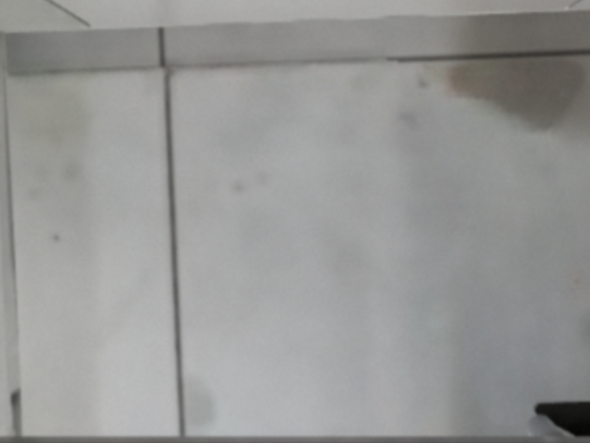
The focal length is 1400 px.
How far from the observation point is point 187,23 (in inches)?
42.11

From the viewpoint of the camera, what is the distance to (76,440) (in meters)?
0.03

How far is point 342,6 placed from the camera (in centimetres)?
99.4

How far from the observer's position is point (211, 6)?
0.97m

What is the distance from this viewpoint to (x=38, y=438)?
34 mm
